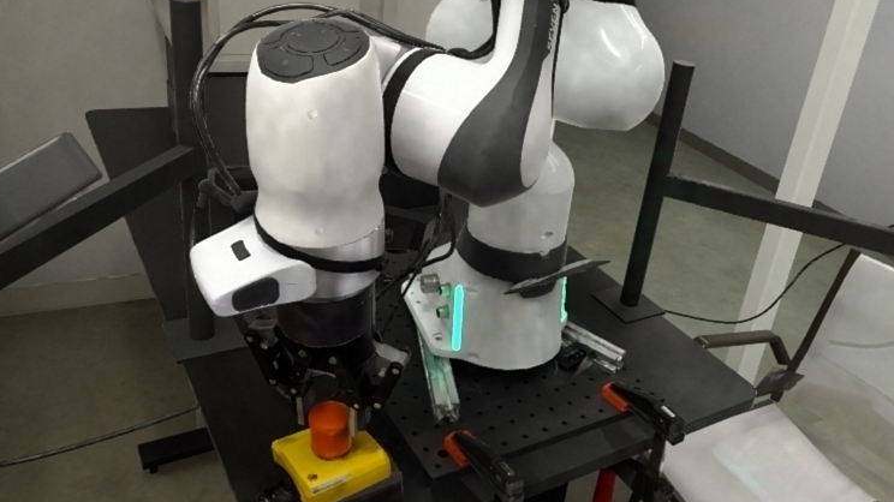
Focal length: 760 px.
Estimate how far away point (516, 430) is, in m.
0.797
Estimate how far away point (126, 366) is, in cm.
204.2
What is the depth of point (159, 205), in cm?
115.0
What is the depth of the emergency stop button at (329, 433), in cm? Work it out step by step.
True size ≈ 4.7 cm
Opposite edges: (328, 401), (331, 457)
Size in pixels = √((331 − 328)² + (457 − 401)²) = 56 px
Depth = focal length × true size / size in pixels = 760 × 4.7 / 56 = 63.8 cm
